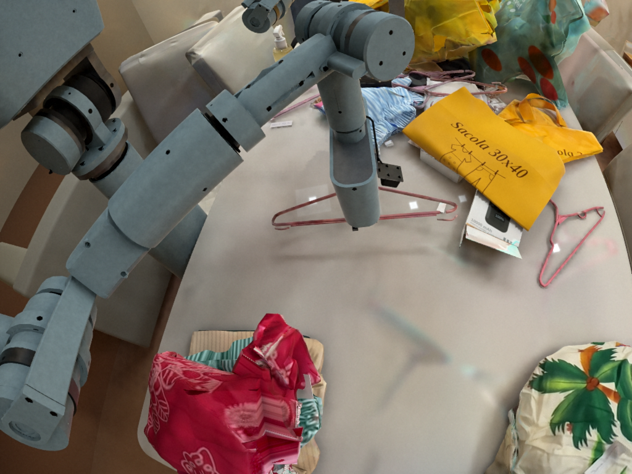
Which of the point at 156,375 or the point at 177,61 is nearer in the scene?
the point at 156,375

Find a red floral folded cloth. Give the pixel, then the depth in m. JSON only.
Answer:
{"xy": [186, 399], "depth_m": 0.254}

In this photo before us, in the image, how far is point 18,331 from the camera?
0.452 ft

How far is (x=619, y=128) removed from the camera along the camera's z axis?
1106 millimetres

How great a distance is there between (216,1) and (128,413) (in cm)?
249.2

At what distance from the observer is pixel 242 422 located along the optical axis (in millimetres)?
240

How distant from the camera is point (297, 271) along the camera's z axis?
51.6 centimetres

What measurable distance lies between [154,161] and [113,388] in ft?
5.417

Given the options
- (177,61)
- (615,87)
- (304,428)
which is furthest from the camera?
(177,61)

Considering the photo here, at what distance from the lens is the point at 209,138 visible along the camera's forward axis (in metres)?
0.181

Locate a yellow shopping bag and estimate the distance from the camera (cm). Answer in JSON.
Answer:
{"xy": [513, 153], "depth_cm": 48.4}

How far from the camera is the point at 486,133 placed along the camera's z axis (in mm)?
531

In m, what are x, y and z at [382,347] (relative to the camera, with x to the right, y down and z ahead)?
(0.100, 0.165, 0.428)

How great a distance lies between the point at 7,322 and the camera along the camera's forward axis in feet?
0.462

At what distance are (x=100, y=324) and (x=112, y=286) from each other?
1.091 m

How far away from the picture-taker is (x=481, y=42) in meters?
0.559

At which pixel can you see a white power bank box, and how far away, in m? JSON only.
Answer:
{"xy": [481, 228], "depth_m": 0.459}

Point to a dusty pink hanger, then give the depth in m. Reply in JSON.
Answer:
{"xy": [297, 224], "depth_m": 0.503}

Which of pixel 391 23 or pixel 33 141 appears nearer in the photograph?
pixel 391 23

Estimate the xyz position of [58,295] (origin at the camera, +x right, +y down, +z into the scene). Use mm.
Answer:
(-209, 48, 183)

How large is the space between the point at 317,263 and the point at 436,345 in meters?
0.237
